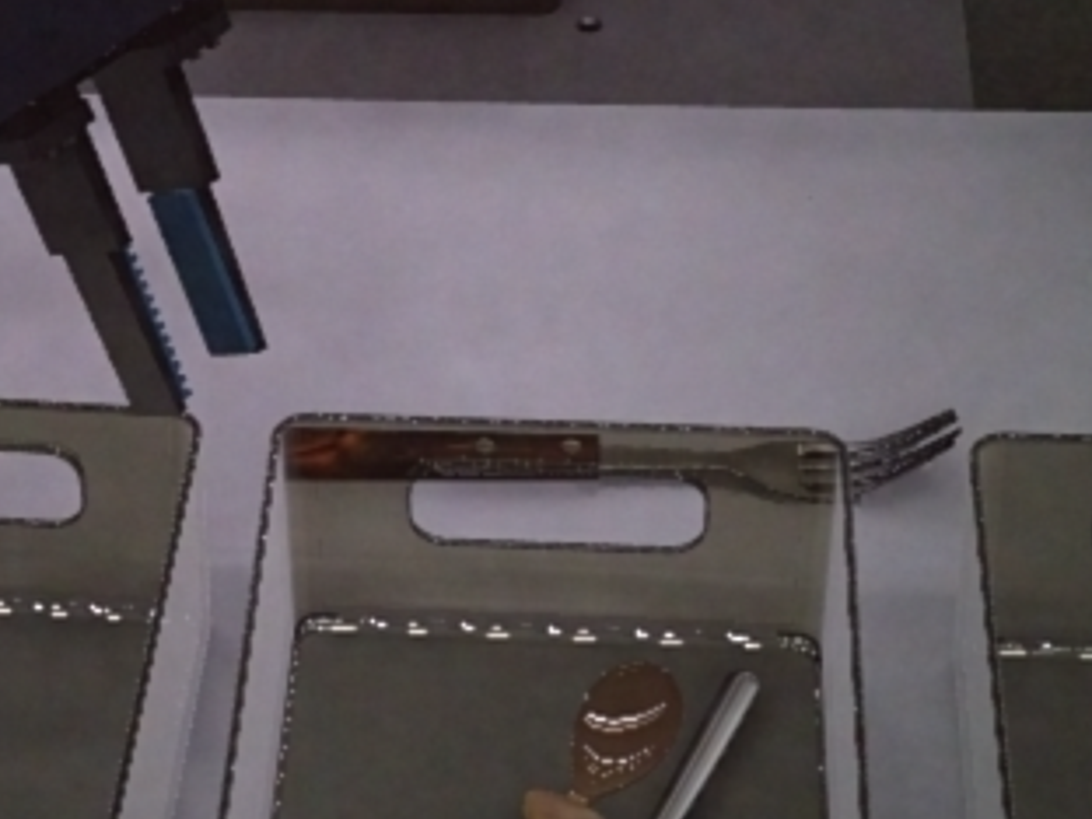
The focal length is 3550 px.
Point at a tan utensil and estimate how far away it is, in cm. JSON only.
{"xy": [624, 712], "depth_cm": 96.3}
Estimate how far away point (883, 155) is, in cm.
117.9
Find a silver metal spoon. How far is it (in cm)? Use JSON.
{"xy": [740, 684], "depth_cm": 97.3}
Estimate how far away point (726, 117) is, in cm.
120.3
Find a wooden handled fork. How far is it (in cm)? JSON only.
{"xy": [901, 470], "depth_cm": 103.7}
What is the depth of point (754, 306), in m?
1.12
